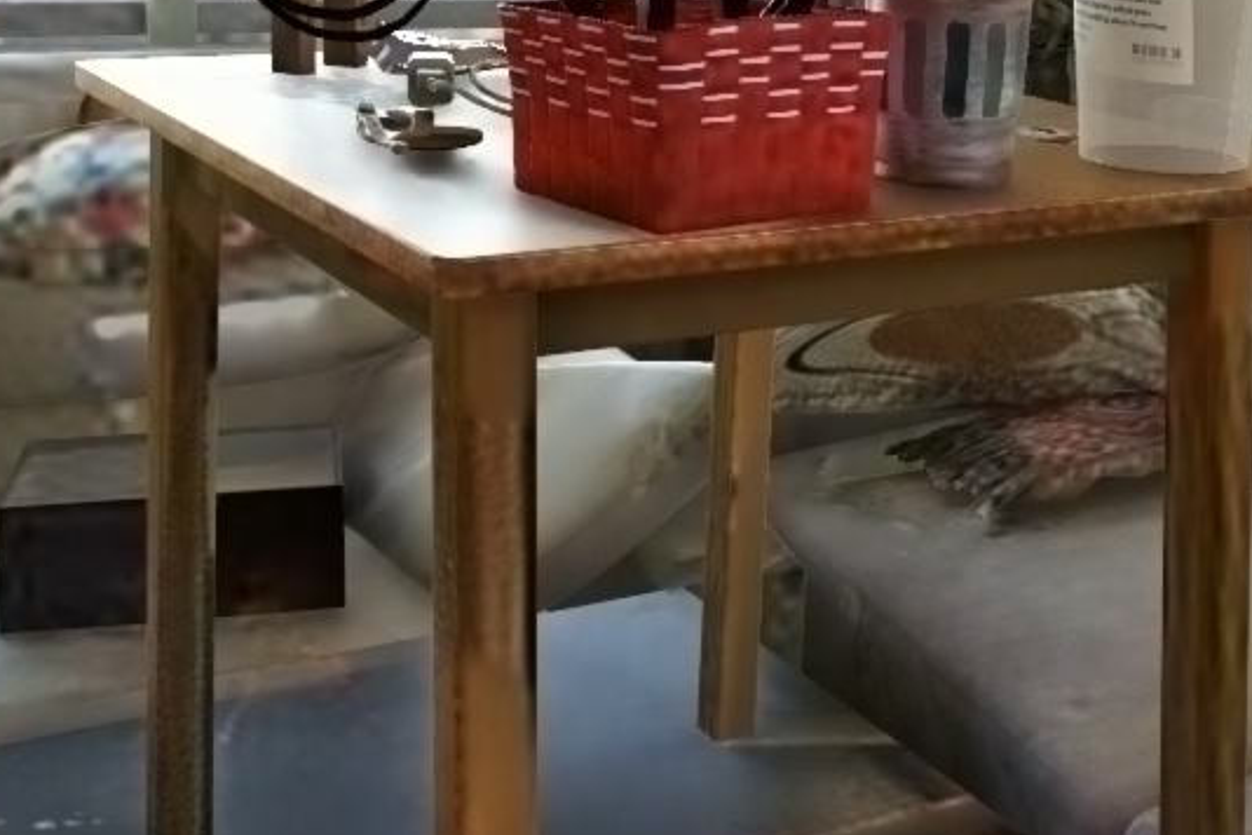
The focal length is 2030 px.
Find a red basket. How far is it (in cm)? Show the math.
Pixel: (709, 113)
Edges: (511, 123), (878, 99)
Size in pixels = sqrt((878 - 511)**2 + (123 - 99)**2) = 368 px
Actual size ~ 16.2 cm
Distance from the camera = focal length * actual size / size in pixels = 2030 * 16.2 / 368 = 89.4 cm
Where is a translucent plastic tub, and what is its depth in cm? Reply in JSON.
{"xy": [1168, 1], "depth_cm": 97.9}
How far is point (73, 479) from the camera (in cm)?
187.7
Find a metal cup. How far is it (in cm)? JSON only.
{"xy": [950, 106], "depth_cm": 93.3}
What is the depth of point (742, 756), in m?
1.53
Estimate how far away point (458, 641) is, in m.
0.84
